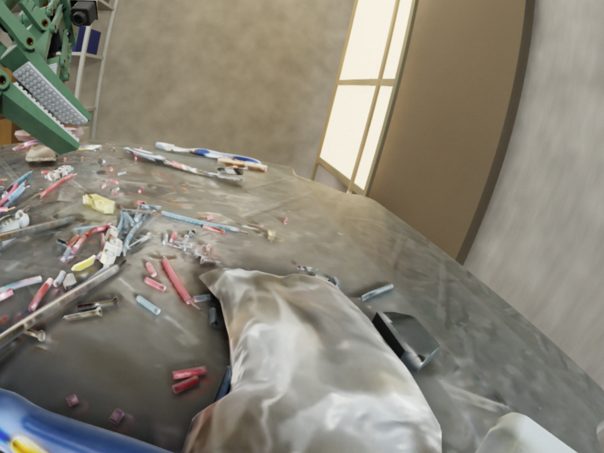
Between the point at (133, 422) and the point at (381, 170), the nearer to the camera turns out to be the point at (133, 422).
Between the point at (240, 428) and the point at (164, 364), the nearer to the camera turns out to be the point at (240, 428).
Between the screwdriver near (18, 328) and the point at (89, 265), the nearer to the camera turns out to be the screwdriver near (18, 328).
Between the point at (190, 418) and the point at (381, 139), the nearer to the camera turns out to be the point at (190, 418).
